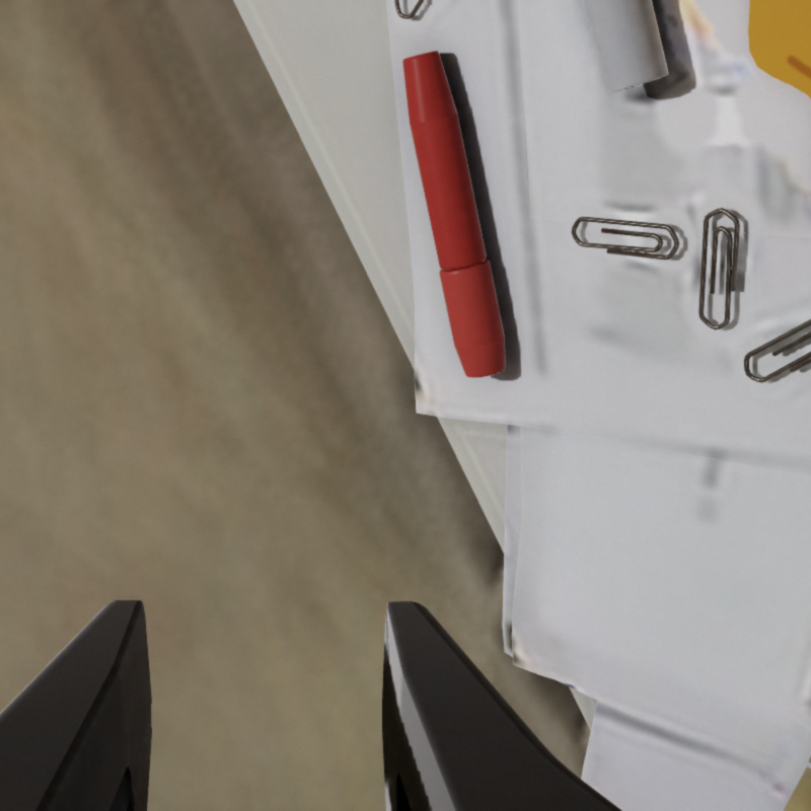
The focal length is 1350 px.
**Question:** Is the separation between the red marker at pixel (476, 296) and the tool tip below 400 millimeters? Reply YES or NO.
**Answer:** YES.

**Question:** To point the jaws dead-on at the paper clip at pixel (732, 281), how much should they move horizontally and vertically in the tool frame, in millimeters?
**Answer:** The alignment correction needed for the paper clip at pixel (732, 281) in the end effector's frame is 84 millimeters right and 25 millimeters down.

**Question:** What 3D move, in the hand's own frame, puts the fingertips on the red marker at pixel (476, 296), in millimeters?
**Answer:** Move the gripper 43 millimeters right, 44 millimeters down and 165 millimeters forward.

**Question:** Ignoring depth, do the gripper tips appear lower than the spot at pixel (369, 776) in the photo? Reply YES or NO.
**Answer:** NO.

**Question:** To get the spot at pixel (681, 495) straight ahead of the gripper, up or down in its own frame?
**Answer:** To aim directly at the spot at pixel (681, 495), the end effector must shift, in its own frame, down.

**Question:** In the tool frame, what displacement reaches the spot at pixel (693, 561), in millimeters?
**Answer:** Measured from the fingertips in the tool frame, the spot at pixel (693, 561) lies 87 millimeters right, 87 millimeters down and 133 millimeters forward.

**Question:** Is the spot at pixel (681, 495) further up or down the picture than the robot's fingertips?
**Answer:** The spot at pixel (681, 495) is further up in the picture.

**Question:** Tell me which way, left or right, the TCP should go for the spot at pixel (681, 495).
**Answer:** Confirmed: right.

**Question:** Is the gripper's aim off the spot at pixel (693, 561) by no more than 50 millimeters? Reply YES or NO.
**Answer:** NO.

